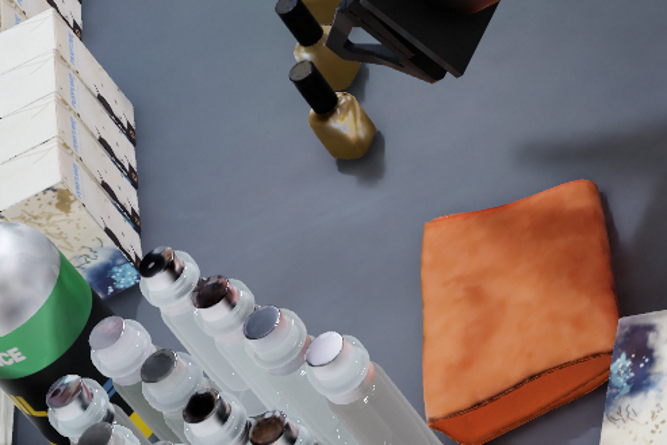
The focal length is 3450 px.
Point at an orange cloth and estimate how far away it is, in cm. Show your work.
Position in the image: (549, 326)
Edges: (423, 329), (616, 297)
Size in pixels = √((616 - 423)² + (329 - 297)²) = 196 px
Physical size ≈ 10.3 cm
Distance from the camera = focal length · physical size / size in pixels = 3450 · 10.3 / 196 = 181.3 cm
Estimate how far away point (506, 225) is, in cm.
179.7
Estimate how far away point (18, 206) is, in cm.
187.9
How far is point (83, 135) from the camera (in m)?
1.940
